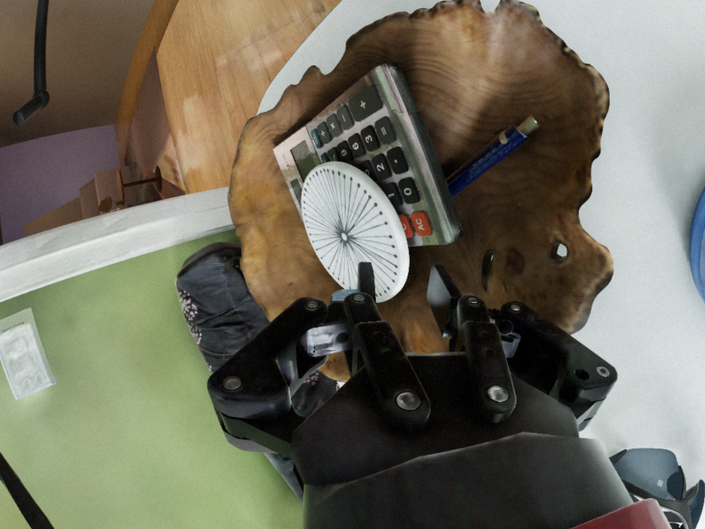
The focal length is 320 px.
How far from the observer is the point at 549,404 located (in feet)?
0.255

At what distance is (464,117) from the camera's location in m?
0.150

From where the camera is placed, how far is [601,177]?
0.444 feet

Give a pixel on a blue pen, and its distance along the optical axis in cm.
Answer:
[491,157], 14.5 cm

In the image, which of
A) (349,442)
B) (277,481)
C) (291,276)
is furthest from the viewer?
(277,481)

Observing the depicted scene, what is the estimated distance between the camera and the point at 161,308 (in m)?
0.713

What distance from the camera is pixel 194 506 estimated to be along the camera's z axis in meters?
0.604

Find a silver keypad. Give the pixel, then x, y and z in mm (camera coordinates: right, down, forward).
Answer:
(391,128), at (20, -70, 156)

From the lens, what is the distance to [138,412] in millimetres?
602

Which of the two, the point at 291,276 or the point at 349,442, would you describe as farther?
the point at 291,276

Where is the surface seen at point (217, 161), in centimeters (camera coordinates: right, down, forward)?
(-83.5, -63.3, 181.1)

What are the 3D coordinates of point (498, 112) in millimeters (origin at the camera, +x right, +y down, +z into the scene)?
(74, -77, 141)

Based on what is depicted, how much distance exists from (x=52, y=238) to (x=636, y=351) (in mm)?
954

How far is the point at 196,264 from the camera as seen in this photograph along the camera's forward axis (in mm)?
616

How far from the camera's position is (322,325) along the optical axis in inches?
4.75

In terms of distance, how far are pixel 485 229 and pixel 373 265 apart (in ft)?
0.252

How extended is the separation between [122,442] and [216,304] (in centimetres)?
43.6

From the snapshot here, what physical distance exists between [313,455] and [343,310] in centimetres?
6.9
